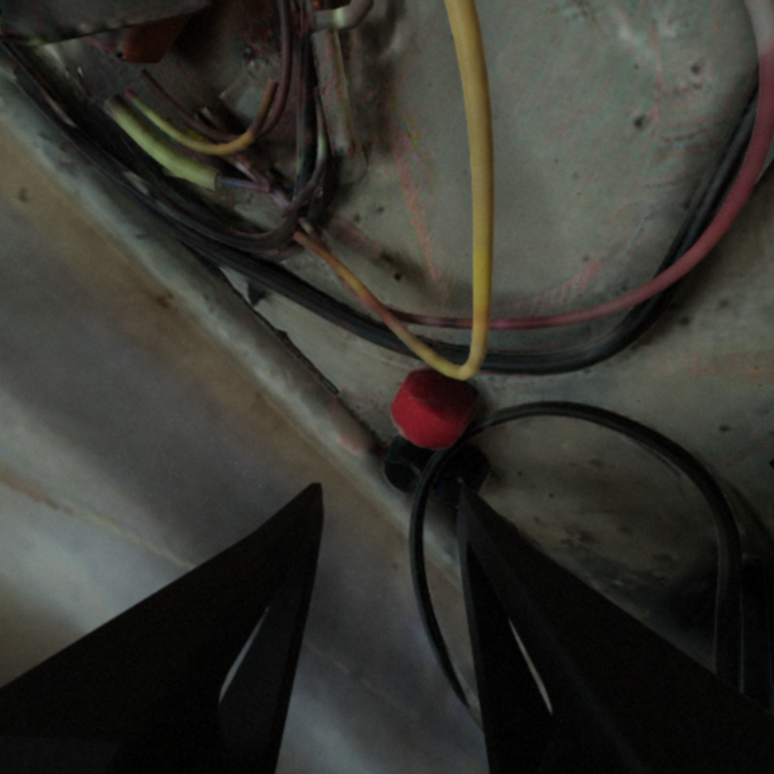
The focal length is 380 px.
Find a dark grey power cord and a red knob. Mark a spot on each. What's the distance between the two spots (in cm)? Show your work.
Dark grey power cord: pixel (731, 599), depth ≈ 12.0 cm
Red knob: pixel (426, 394), depth ≈ 12.4 cm
Gap in the image plane ≈ 11.7 cm
Depth gap = 12.4 - 12.0 = 0.4 cm
Total distance = sqrt(gap in the image plane^2 + depth gap^2) = sqrt(11.7^2 + 0.4^2) = 11.7 cm
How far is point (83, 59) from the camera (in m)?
0.131
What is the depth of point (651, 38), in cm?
7.3
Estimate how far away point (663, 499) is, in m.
0.129
